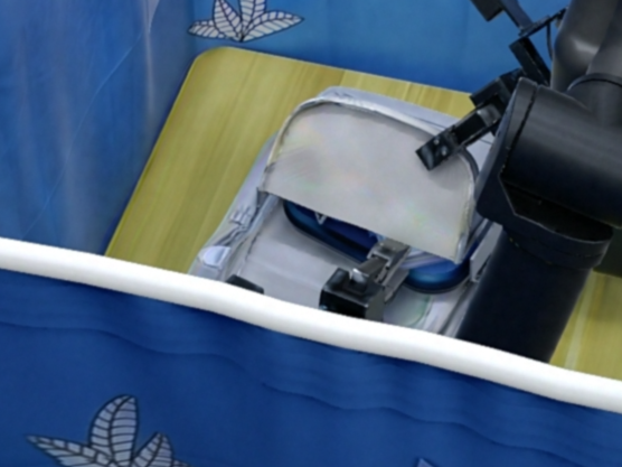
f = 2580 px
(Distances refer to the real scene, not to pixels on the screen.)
Question: Measure pixel <620, 280> to pixel <555, 187>, straight line. A rough figure will do.
Answer: 0.7 m

Question: Range to pixel <463, 37>? A rough figure will do.
Answer: 3.1 m

Question: How far away from the viewer does pixel <620, 280> sit? A rough figure will do.
Answer: 2.9 m

Question: Given pixel <580, 255> and pixel <418, 254>, return the one farther from the camera.
Answer: pixel <418, 254>

Question: What distance is pixel <383, 118> from the camera at? A rough figure will do.
Answer: 2.7 m

Question: Depth of pixel <555, 187> from the viewer? A rough figure will do.
Answer: 2.1 m

Question: Is it more than 1.3 m from the camera to pixel <503, 167>?
Answer: yes

